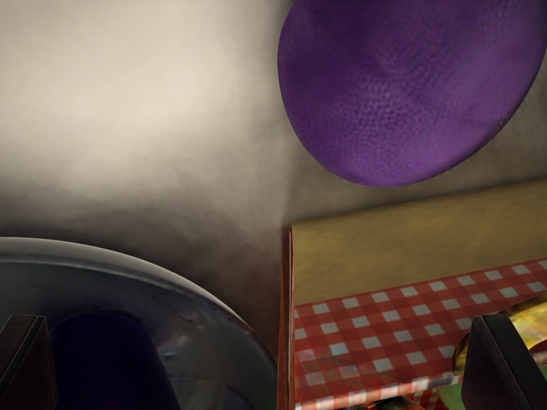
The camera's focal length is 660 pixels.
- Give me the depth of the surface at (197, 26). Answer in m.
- roughly 0.214 m
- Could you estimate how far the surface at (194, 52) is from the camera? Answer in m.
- roughly 0.220 m
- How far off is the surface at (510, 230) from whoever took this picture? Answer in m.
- roughly 0.265 m
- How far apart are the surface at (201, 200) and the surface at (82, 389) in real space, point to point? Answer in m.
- roughly 0.085 m
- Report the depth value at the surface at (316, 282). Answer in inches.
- roughly 9.6 in
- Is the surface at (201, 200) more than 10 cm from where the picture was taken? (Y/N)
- Y
